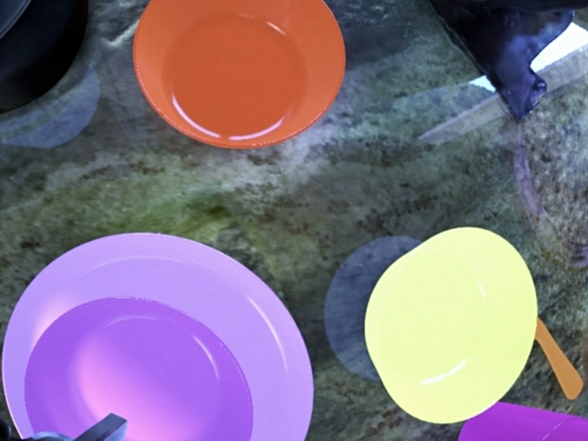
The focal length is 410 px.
As the crow flies, the orange bowl @ column 209, row 61 to the yellow bowl @ column 455, row 347 is 26.0 centimetres.
From the viewpoint of this photo, the orange knife @ column 570, row 383 is 28.6 centimetres away.
The z-distance from the camera to the orange bowl @ column 209, row 61 is 24.7 centimetres.
Comparing the spot at column 69, row 60 and the yellow bowl @ column 455, row 347, the smaller distance from the camera belongs to the spot at column 69, row 60.
Looking through the camera, the spot at column 83, row 7 is about 21.8 centimetres away.
Seen from the camera, of the spot at column 124, row 429 and the spot at column 501, row 51 the further one is the spot at column 501, row 51.
The distance from the camera to the spot at column 567, row 8 comes out to 29.6 centimetres.
